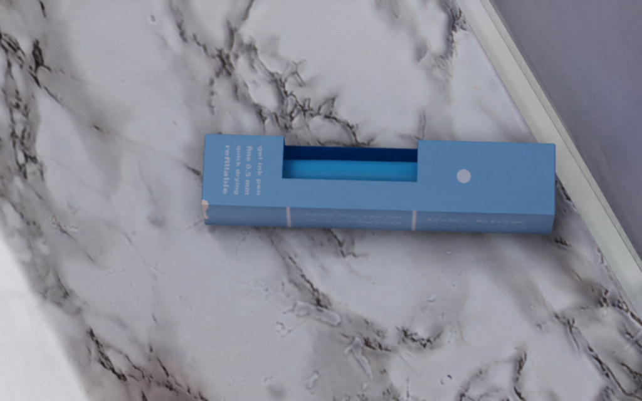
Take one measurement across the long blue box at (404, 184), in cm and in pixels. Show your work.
Physical size ≈ 16.5 cm
Edges: (202, 179), (555, 189)
Size in the image = √((555 - 202)² + (189 - 179)²) = 353 px
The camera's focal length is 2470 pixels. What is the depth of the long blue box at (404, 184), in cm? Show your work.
Distance from the camera = focal length · physical size / size in the image = 2470 · 16.5 / 353 = 115.5 cm
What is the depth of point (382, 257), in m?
1.175
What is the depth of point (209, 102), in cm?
120.2
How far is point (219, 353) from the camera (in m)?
1.161
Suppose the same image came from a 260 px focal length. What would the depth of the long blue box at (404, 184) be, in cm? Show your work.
Distance from the camera = focal length · physical size / size in the image = 260 · 16.5 / 353 = 12.2 cm
